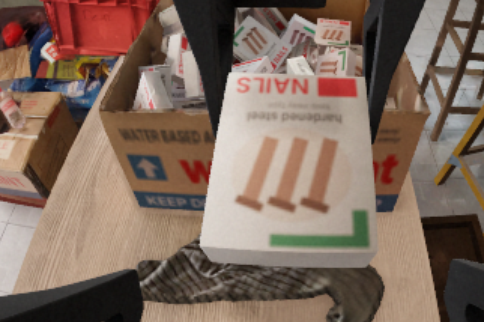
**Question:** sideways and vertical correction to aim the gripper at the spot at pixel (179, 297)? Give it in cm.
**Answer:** Left 14.7 centimeters; down 25.2 centimeters

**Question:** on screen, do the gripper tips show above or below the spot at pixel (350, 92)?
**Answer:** Below

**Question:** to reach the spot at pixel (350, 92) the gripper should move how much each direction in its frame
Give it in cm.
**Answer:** Right 2.8 centimeters; up 4.4 centimeters; forward 9.3 centimeters

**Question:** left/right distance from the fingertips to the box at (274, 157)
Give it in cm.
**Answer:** Left 0.8 centimeters

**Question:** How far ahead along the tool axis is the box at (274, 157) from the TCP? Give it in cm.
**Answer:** 6.6 centimeters

